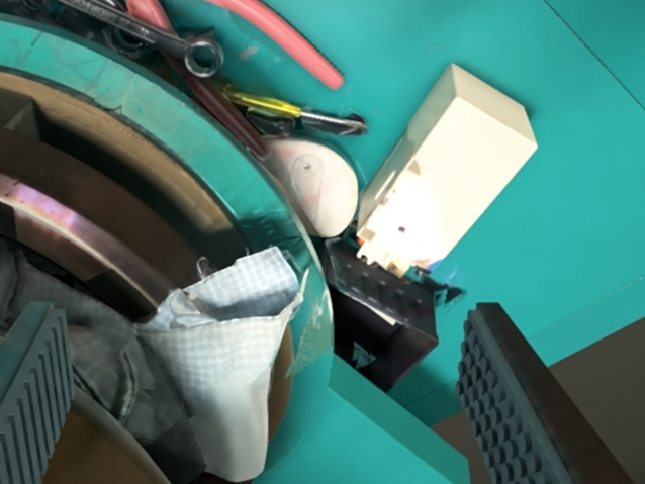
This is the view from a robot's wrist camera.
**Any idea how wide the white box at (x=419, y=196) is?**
Approximately 8.6 centimeters.

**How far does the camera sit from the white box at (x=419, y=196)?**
Approximately 48.5 centimeters.

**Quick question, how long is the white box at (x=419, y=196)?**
Approximately 16.4 centimeters.

